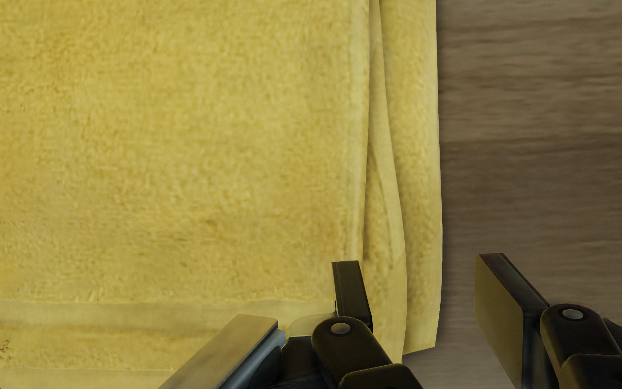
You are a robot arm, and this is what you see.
jaw tips to the spot at pixel column 24, row 85 forward along the gripper's pointing direction ... 6.0 centimetres
the spot at pixel column 24, row 85 up/down from approach axis (gripper frame) ... Up by 5.2 centimetres
the spot at pixel column 361, row 185 depth along approach from the gripper tips ... 5.1 centimetres
gripper-frame offset to the spot at pixel column 469, row 345 ... Right by 3.7 centimetres, down by 5.5 centimetres and forward by 6.3 centimetres
